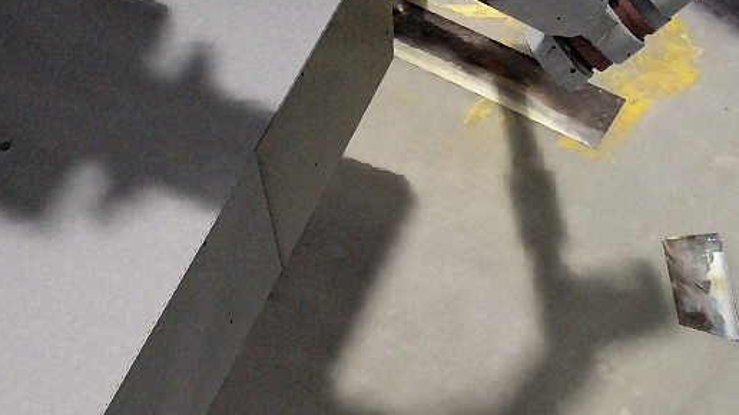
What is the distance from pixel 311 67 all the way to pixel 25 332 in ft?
1.029

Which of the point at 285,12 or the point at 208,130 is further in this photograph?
the point at 285,12

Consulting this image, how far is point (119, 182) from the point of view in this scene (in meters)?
0.857

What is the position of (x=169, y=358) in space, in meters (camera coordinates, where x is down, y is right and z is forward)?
(0.114, -0.150, 0.838)

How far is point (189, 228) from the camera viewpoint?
2.733 feet

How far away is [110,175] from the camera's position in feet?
2.825

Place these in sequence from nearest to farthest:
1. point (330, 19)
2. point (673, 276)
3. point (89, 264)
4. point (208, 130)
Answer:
point (89, 264) → point (208, 130) → point (330, 19) → point (673, 276)

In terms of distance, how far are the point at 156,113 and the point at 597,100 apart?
66.5cm

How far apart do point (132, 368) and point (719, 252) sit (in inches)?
29.16

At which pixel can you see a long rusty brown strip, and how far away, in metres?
(510, 83), 1.391 metres

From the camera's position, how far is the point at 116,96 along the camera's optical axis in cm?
90.1

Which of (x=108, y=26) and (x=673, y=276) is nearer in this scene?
(x=108, y=26)

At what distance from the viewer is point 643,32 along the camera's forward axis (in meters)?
0.881

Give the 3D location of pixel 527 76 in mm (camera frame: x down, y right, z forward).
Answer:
(-167, 201, 1396)

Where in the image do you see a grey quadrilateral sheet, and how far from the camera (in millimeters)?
(696,306), 1216 millimeters

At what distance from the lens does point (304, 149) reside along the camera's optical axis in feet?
3.211

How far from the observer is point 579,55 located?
89.6 centimetres

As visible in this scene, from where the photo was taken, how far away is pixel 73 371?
77.5 centimetres

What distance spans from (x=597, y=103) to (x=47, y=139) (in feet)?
2.396
